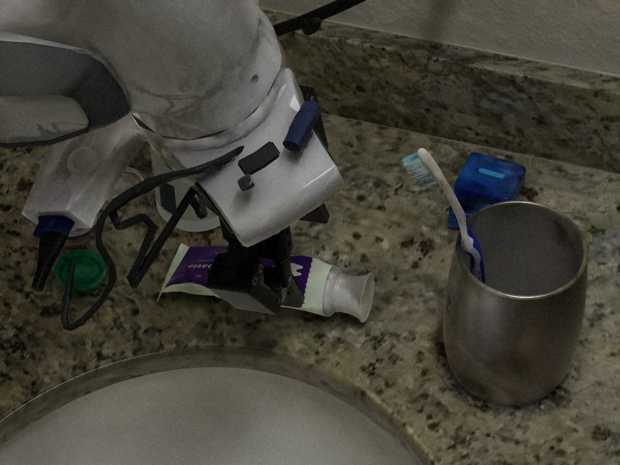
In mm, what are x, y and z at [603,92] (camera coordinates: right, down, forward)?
(199, -95, 1149)

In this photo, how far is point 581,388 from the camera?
107.5cm

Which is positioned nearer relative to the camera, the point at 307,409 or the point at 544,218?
the point at 544,218

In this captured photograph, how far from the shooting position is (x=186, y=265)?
113.3 centimetres

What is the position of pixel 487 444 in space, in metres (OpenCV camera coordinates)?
(0.110, 0.132, 1.047)

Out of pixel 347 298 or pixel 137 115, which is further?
pixel 347 298

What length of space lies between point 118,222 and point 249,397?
11.65 inches

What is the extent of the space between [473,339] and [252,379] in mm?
178

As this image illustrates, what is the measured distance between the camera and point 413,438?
1.052 meters

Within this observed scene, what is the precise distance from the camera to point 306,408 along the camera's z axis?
1133 millimetres

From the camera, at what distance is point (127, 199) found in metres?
0.865

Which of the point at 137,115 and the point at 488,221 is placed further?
the point at 488,221

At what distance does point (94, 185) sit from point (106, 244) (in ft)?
0.805

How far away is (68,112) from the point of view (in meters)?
0.822

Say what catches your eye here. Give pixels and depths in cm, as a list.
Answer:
- metal cup (528, 275): 108.8 cm

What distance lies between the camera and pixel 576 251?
103.4 centimetres

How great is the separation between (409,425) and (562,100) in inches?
10.35

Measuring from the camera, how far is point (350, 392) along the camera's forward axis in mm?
1080
